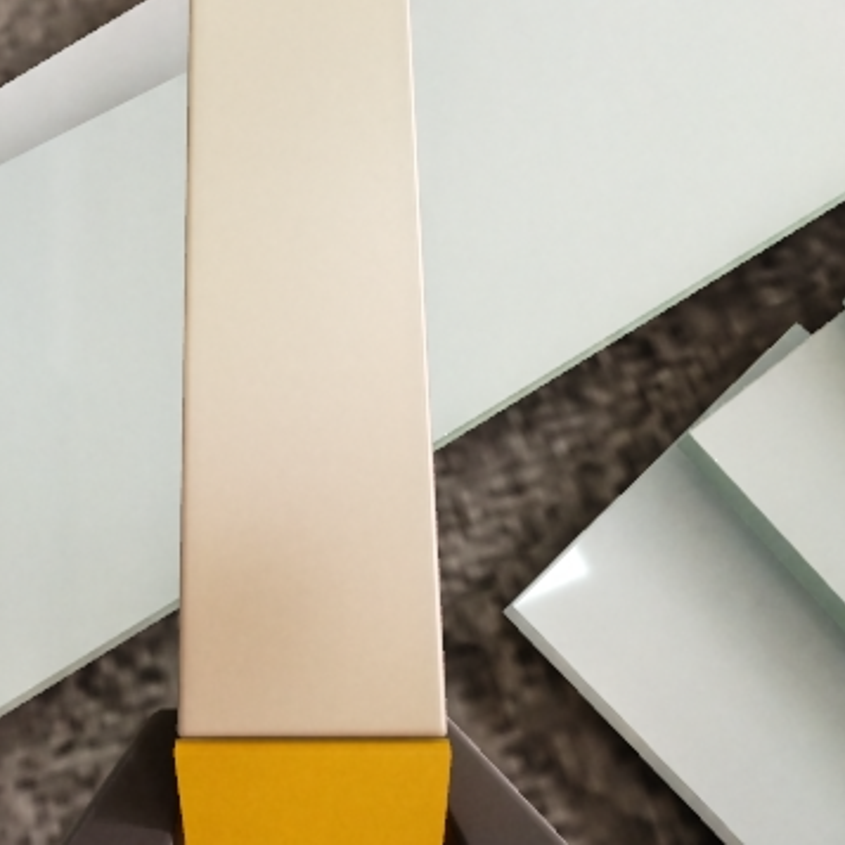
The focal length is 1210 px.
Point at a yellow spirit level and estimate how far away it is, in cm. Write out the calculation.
Position in the image: (266, 360)
Endpoints: (184, 333), (425, 333)
Span in pixels = 425 - 184 = 241 px
Physical span ≈ 1.6 cm
Distance from the camera = focal length × physical span / span in pixels = 1210 × 1.6 / 241 = 8.0 cm
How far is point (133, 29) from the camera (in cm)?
18.1
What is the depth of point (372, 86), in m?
0.087
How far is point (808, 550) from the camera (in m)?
0.146
